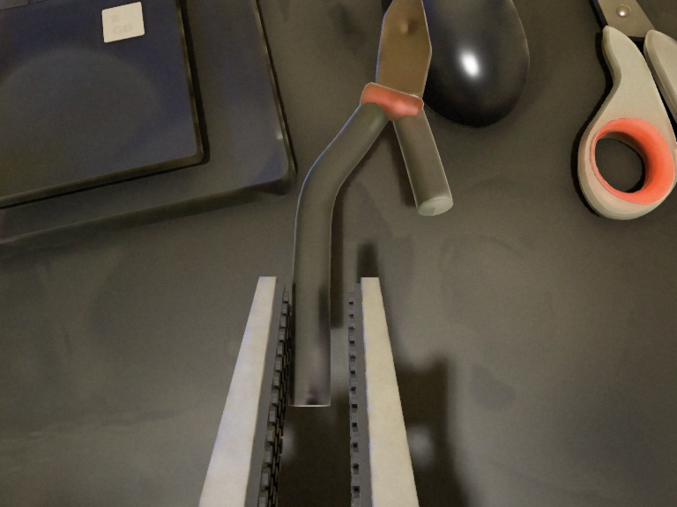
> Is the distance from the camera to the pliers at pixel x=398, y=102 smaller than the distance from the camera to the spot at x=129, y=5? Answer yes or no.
yes
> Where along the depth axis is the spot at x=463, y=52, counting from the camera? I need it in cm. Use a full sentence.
From where the picture was taken, the spot at x=463, y=52 is about 18.9 centimeters away.
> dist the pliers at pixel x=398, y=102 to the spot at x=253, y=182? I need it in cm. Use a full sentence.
Going straight from the pliers at pixel x=398, y=102 to the spot at x=253, y=182 covers 7.9 centimeters.
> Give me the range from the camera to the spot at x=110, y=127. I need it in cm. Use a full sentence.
The range from the camera to the spot at x=110, y=127 is 18.5 centimeters.
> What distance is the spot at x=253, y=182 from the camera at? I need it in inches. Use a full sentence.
In this image, the depth of the spot at x=253, y=182 is roughly 7.6 inches.
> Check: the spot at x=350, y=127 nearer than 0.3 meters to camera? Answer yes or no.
yes
